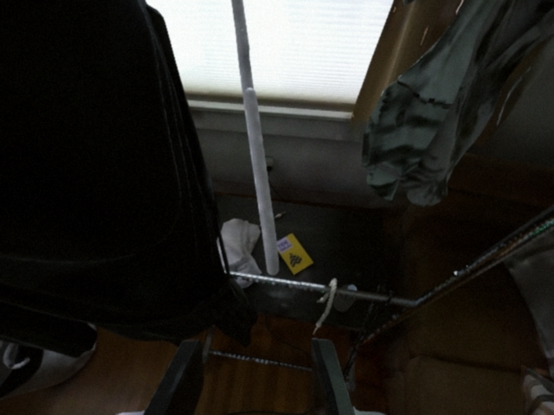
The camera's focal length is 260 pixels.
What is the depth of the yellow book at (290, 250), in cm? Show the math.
Actual span ≈ 17.3 cm
Edge pixels: (283, 238), (303, 269)
Apparent span = √((303 - 283)² + (269 - 238)²) = 37 px
Distance = focal length · actual span / apparent span = 260 · 17.3 / 37 = 121.6 cm
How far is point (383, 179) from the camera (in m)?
0.271
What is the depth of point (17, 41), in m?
0.224
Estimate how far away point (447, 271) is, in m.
1.154
